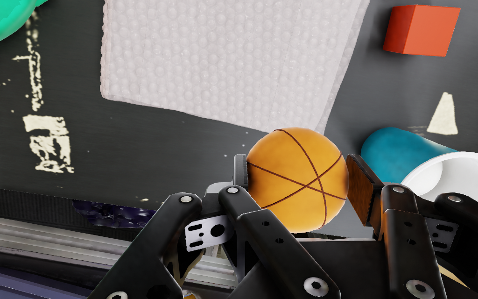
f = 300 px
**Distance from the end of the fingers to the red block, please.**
about 8.8 in

